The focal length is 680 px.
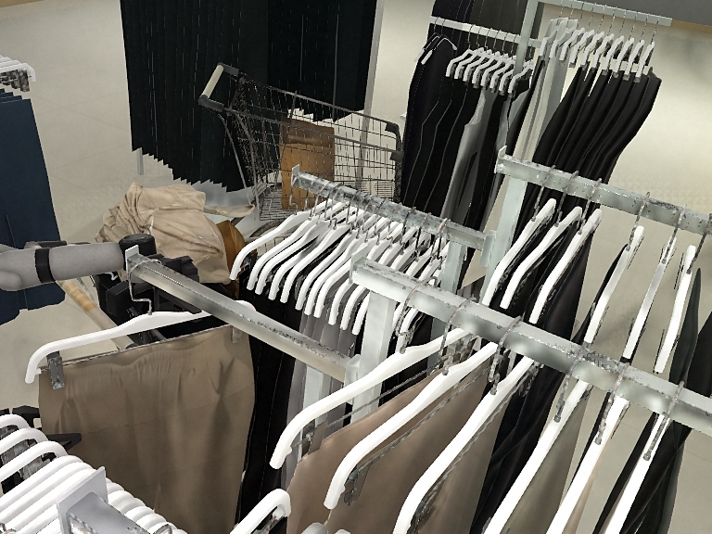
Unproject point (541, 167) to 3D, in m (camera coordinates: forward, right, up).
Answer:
(1.079, 0.293, 0.157)

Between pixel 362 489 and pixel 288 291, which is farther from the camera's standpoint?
pixel 288 291

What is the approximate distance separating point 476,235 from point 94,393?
0.68 metres

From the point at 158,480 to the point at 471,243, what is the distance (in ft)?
2.30

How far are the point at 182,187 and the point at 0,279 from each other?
523mm

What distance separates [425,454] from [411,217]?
18.74 inches

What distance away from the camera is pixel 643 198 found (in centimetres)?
101.7

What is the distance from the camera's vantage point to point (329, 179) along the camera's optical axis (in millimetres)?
2860

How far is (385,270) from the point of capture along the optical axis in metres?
0.76

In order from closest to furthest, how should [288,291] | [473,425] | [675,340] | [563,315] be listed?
[473,425]
[675,340]
[563,315]
[288,291]

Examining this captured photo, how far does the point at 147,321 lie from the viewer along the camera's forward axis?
103.7cm

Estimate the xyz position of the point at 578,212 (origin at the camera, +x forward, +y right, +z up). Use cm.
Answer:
(121.4, 39.6, 9.6)

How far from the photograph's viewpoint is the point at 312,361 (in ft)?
2.85

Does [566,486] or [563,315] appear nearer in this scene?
[563,315]

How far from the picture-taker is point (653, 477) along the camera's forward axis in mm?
998

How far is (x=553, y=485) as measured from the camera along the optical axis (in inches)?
33.29

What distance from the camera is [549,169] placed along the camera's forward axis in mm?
1076
